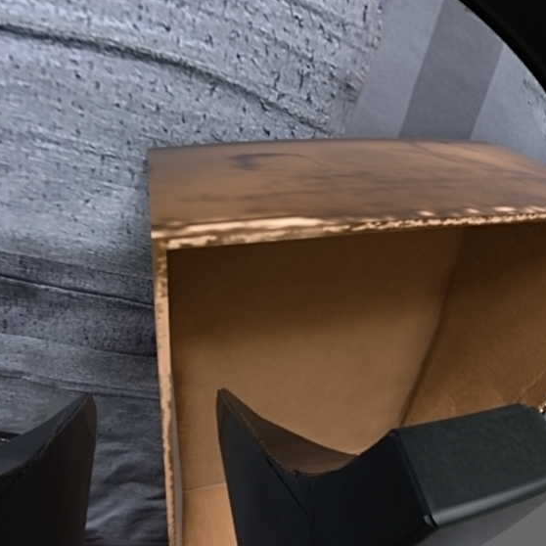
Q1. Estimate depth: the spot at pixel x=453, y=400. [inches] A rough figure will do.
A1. Around 12 inches.

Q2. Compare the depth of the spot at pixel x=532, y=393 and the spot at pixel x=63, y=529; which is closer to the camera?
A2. The spot at pixel x=63, y=529 sits closer.

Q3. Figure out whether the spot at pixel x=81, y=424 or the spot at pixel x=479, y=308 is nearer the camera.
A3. Should be the spot at pixel x=81, y=424.

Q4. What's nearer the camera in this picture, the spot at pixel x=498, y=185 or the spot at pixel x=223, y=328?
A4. The spot at pixel x=498, y=185.

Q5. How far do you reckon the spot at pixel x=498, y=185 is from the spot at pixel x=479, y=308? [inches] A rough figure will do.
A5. Somewhere around 6 inches.

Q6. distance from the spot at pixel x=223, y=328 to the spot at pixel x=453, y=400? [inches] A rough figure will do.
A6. Best guess: 7 inches.

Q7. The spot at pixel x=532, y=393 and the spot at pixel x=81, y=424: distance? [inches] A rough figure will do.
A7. 10 inches

